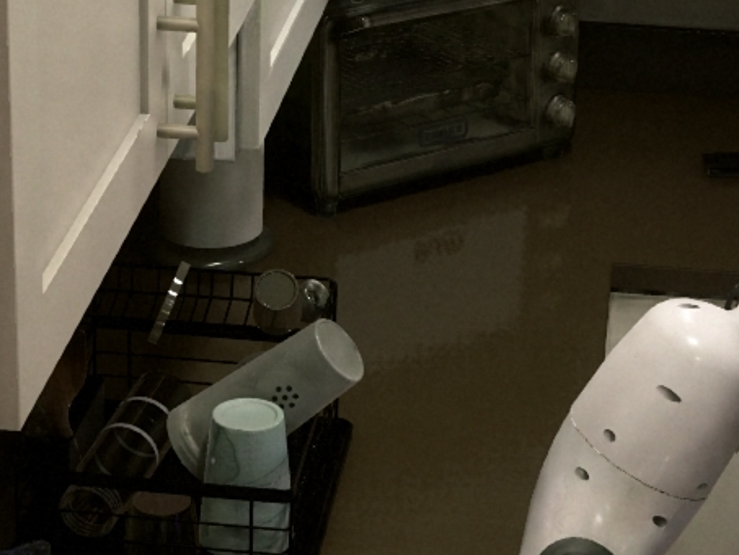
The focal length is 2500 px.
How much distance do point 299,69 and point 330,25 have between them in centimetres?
8.3

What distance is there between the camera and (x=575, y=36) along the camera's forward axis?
332.1cm

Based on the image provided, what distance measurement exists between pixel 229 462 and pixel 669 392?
782mm

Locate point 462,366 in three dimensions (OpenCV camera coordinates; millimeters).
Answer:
(105, 100, 2808)

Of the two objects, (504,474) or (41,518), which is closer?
(41,518)

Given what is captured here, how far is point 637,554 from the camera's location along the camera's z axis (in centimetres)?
164.6

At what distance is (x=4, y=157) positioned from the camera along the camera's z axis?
1289 millimetres

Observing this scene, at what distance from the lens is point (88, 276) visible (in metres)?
1.499

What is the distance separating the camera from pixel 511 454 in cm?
261.6

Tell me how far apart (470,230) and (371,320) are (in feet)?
1.015

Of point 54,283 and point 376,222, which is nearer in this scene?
point 54,283

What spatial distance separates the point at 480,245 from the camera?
3.131m

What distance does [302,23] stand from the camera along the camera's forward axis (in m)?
2.398

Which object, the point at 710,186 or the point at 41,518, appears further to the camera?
the point at 710,186

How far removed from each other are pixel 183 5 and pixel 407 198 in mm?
1500

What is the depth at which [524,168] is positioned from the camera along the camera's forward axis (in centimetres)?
338.1

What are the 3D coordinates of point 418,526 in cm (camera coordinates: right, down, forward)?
(4.8, 24.6, 247.0)

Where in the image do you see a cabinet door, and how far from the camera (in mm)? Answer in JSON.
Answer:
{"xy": [43, 214], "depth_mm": 1395}
